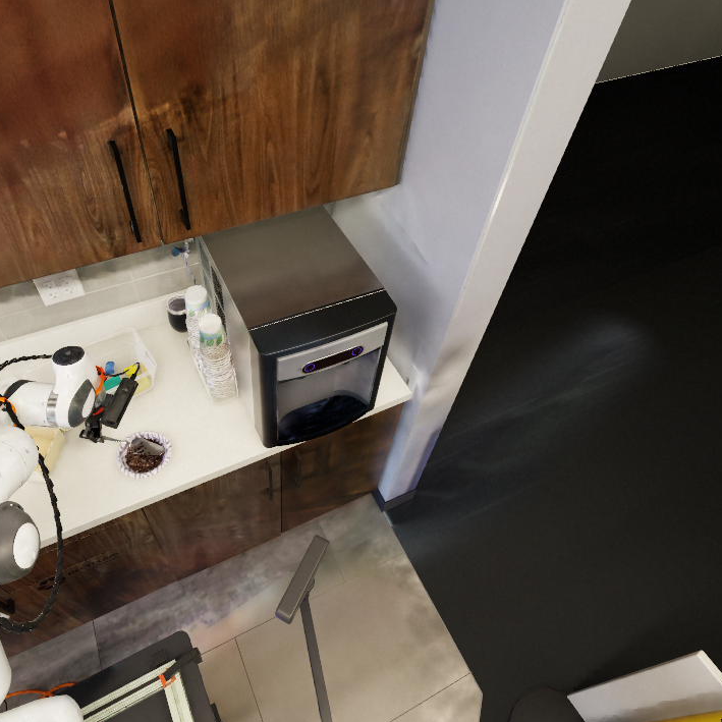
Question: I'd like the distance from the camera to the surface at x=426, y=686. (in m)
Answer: 2.0

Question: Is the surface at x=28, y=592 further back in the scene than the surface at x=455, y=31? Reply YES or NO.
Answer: YES

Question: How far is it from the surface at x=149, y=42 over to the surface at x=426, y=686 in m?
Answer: 2.1

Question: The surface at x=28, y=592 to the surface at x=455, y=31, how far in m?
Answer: 1.8

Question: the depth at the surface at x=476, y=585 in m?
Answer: 2.3

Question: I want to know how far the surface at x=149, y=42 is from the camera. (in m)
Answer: 0.8

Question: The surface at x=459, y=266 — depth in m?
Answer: 1.3

